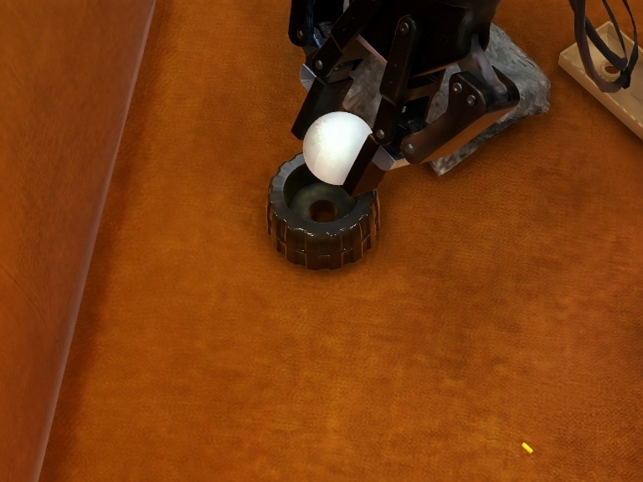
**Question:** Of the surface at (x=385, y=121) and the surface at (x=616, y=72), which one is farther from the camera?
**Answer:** The surface at (x=616, y=72)

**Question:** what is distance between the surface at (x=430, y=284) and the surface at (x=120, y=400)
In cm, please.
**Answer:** 17 centimetres

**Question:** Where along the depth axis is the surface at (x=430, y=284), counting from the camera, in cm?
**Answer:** 80 centimetres

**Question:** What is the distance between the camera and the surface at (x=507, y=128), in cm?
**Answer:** 85 centimetres

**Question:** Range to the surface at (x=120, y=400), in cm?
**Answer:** 77 centimetres

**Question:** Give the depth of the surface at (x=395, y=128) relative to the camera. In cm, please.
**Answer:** 72 centimetres

